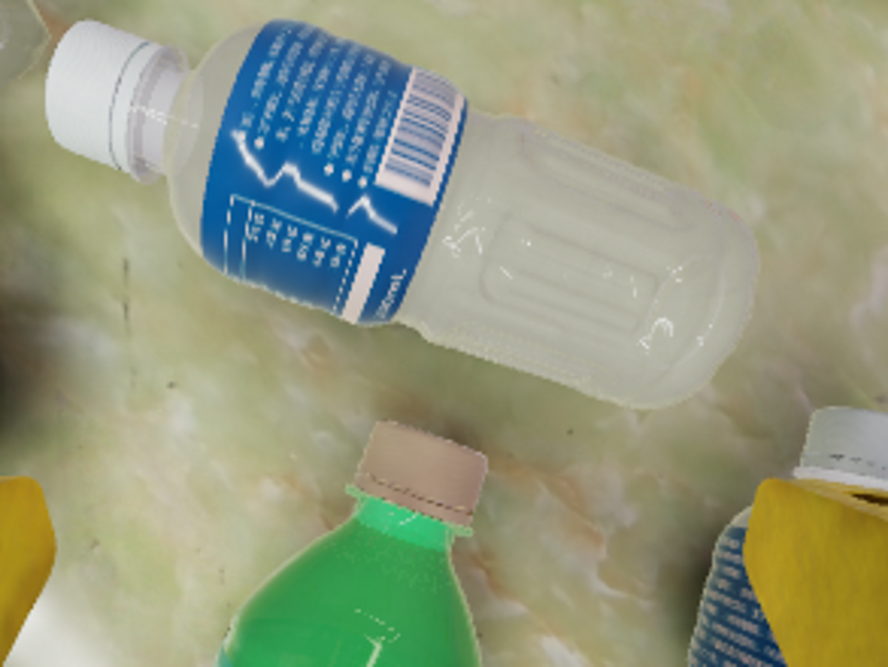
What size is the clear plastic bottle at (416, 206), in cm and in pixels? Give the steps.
Physical span ≈ 14.7 cm
Edge pixels: (133, 98), (741, 332)
Apparent span = √((741 - 133)² + (332 - 98)²) = 651 px
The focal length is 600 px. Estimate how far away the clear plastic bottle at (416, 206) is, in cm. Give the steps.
Distance = focal length · physical span / apparent span = 600 · 14.7 / 651 = 13.5 cm
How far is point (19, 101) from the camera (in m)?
0.172
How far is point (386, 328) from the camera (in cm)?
18.4
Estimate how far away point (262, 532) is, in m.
0.171
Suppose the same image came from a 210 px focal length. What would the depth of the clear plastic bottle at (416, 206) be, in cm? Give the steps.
Distance = focal length · physical span / apparent span = 210 · 14.7 / 651 = 4.7 cm
